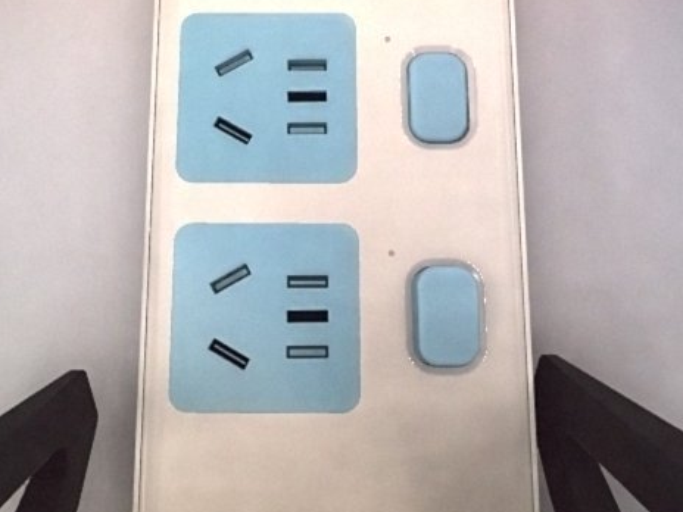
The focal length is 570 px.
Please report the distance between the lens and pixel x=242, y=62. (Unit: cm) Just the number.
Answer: 11.0
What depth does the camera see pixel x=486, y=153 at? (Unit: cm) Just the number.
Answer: 11.0
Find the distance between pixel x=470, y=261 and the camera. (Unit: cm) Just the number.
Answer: 10.7
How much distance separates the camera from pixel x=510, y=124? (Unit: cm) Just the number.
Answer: 11.1
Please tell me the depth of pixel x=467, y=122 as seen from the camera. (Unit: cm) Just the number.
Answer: 11.3
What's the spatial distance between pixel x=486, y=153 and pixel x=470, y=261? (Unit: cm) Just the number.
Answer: 2.1
